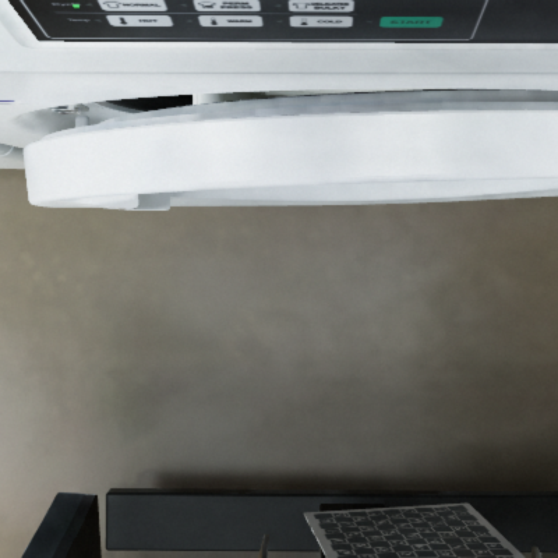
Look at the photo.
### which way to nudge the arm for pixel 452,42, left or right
Right

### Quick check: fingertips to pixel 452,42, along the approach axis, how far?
Around 24.4 cm

